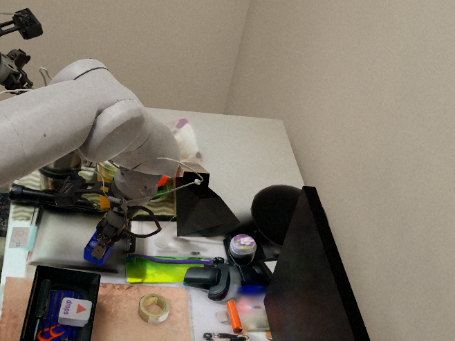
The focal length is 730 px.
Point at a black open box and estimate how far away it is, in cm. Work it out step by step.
Location: (89, 290)
Edges: (24, 316), (93, 326)
Apparent span = √((93 − 24)² + (326 − 316)²) = 70 px
Real span ≈ 11.5 cm
Depth = focal length × real span ÷ apparent span = 730 × 11.5 ÷ 70 = 119.9 cm
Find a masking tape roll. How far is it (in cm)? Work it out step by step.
Location: (153, 316)
Edges: (138, 305), (168, 311)
Apparent span = √((168 − 138)² + (311 − 305)²) = 31 px
Real span ≈ 5.6 cm
Depth = focal length × real span ÷ apparent span = 730 × 5.6 ÷ 31 = 131.9 cm
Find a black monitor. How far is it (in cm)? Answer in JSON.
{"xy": [323, 326], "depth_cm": 110.8}
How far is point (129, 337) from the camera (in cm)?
132.1
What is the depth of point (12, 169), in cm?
83.6
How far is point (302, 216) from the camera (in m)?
1.232
